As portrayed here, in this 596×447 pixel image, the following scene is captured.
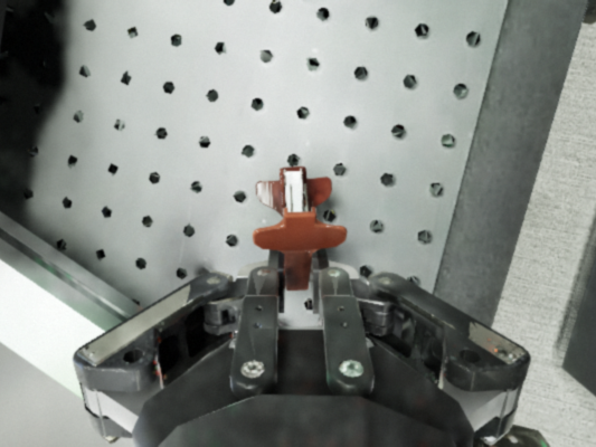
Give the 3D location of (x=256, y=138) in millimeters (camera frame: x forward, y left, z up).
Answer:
(218, 23, 47)

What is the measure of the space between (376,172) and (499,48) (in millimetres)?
91

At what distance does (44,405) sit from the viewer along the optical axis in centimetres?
26.5

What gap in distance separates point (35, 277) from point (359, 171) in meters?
0.176

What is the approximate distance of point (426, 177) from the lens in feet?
0.687

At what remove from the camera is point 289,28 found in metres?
0.210

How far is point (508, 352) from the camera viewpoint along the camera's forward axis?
0.114m

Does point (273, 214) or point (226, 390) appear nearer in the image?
point (226, 390)

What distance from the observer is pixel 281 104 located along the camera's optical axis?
214mm

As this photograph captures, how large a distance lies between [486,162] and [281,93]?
11.7cm

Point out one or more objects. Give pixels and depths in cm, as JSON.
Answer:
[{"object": "reddish-brown staple remover", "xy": [292, 241], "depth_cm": 16.5}]

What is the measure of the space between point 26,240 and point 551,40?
305 mm

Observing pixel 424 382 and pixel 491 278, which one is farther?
pixel 491 278

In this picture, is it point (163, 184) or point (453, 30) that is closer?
point (453, 30)

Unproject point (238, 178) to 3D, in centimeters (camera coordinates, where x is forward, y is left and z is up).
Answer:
(22.1, 3.3, 2.5)

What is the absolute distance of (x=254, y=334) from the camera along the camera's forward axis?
11.5 centimetres

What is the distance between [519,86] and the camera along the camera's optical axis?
21.1 centimetres

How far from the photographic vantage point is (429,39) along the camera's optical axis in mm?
202
